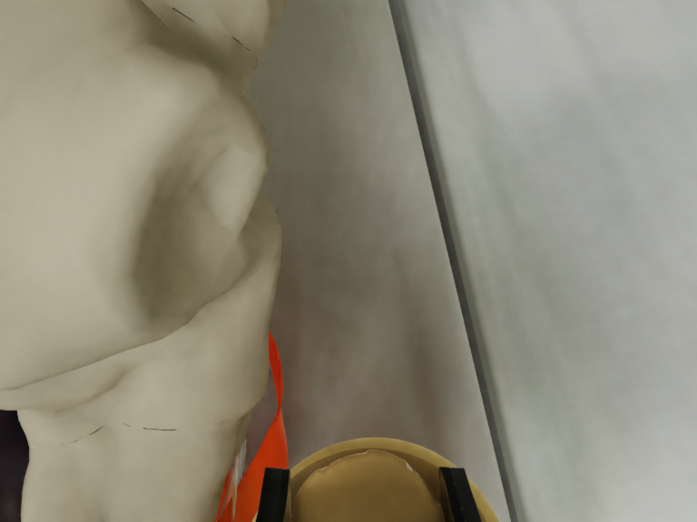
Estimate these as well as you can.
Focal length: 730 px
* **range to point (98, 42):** 6.5 in.
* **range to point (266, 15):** 8.8 in.
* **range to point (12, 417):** 11.7 in.
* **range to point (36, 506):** 11.0 in.
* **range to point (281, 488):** 7.3 in.
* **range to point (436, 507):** 7.1 in.
